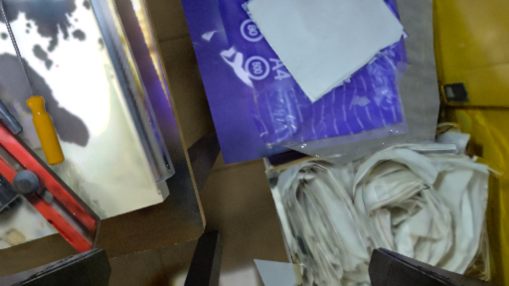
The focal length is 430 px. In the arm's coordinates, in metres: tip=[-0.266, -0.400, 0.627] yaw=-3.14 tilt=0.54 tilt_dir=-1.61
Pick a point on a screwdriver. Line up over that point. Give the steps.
Screwdriver: pixel (49, 137)
Where the gripper would land: (241, 129)
Error right in the picture ≈ -0.154 m
Error up in the picture ≈ 0.017 m
Picture right, in the arm's axes = (cos(yaw), sin(yaw)) = (cos(-3.14), sin(-3.14)) = (-1.000, -0.002)
Picture up, in the arm's axes = (-sin(yaw), cos(yaw)) = (0.002, -1.000)
Move = error right × picture right + error up × picture up = -0.154 × (-1.000, -0.002) + 0.017 × (0.002, -1.000) = (0.154, -0.017) m
New position = tip + move = (-0.266, -0.400) + (0.154, -0.017) = (-0.112, -0.417) m
Distance to move = √(0.154² + (-0.017)²) = 0.155 m
Lined up before the move (within 0.02 m)? 0.155 ≥ 0.02, so no
